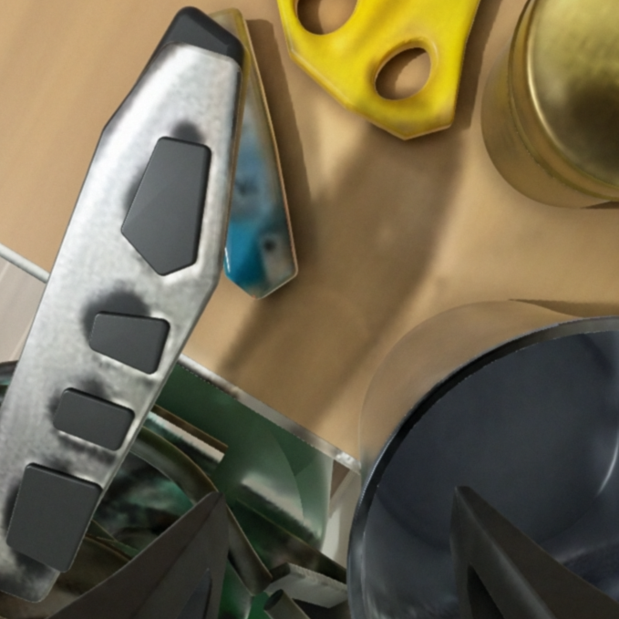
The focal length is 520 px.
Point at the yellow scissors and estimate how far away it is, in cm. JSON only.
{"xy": [437, 8], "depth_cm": 16.0}
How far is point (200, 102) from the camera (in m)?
0.113
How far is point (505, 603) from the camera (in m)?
0.075
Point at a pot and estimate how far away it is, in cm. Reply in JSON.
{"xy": [98, 299], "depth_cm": 12.3}
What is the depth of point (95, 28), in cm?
17.2
